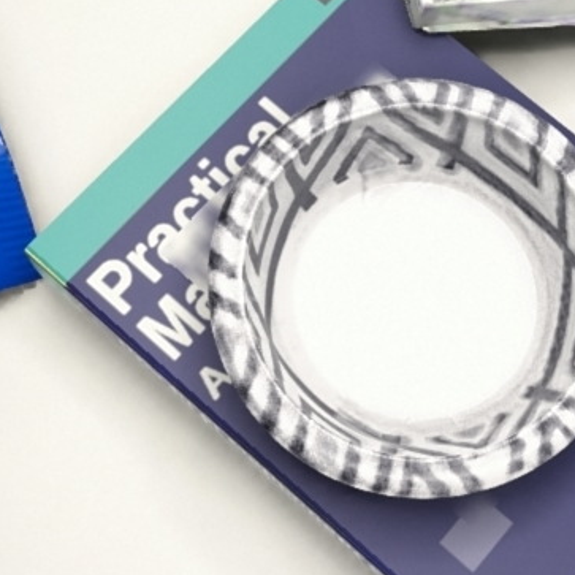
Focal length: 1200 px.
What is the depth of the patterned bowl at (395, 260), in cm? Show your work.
Real size ≈ 15.2 cm
Edges: (325, 98), (515, 478)
Size in pixels = √((515 − 325)² + (478 − 98)²) = 425 px
Depth = focal length × real size / size in pixels = 1200 × 15.2 / 425 = 42.9 cm
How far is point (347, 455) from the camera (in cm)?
40.7
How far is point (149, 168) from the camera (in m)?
0.47
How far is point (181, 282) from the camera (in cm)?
45.7
